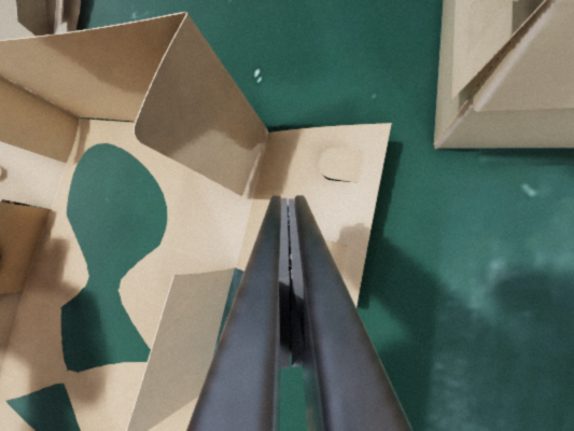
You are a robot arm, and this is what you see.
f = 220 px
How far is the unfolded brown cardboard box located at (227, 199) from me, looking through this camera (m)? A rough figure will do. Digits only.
0.18
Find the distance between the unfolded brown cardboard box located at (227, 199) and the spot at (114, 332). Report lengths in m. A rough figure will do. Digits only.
0.16
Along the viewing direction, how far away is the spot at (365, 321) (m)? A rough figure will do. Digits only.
0.14
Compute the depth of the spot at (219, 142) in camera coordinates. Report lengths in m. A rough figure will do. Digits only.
0.13
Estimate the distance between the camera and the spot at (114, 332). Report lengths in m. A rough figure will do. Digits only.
0.19
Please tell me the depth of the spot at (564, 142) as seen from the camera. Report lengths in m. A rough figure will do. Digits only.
0.11
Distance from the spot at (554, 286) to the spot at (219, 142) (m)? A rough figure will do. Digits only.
0.19
